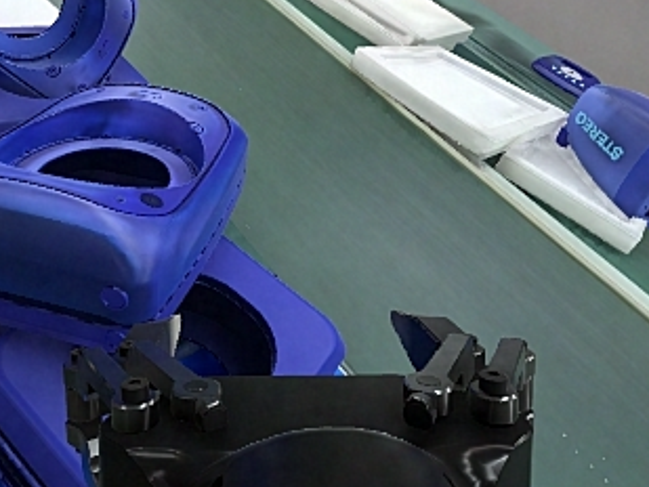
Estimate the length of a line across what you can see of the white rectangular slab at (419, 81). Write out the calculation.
Physical size ≈ 37.0 cm
Endpoints: (357, 49), (532, 140)
Size in pixels = √((532 − 357)² + (140 − 49)²) = 197 px
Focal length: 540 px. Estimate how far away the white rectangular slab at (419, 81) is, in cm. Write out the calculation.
Depth = focal length × physical size ÷ size in pixels = 540 × 37.0 ÷ 197 = 101.4 cm
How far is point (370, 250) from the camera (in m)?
0.682
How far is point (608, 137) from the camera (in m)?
0.963
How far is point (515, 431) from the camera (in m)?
0.112
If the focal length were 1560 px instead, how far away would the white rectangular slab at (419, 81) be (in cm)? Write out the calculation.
Depth = focal length × physical size ÷ size in pixels = 1560 × 37.0 ÷ 197 = 293.0 cm
